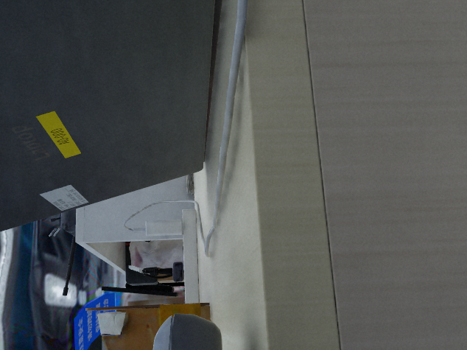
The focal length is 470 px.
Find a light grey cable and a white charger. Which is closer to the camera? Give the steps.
Light grey cable: at (236, 51), depth: about 18.7 cm
White charger: at (157, 225), depth: about 84.7 cm
Depths: 18.7 < 84.7
Answer: light grey cable
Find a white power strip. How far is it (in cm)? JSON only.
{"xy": [188, 247], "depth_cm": 85.2}
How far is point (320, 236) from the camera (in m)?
0.168
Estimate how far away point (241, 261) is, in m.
0.220
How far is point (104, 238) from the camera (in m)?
0.962
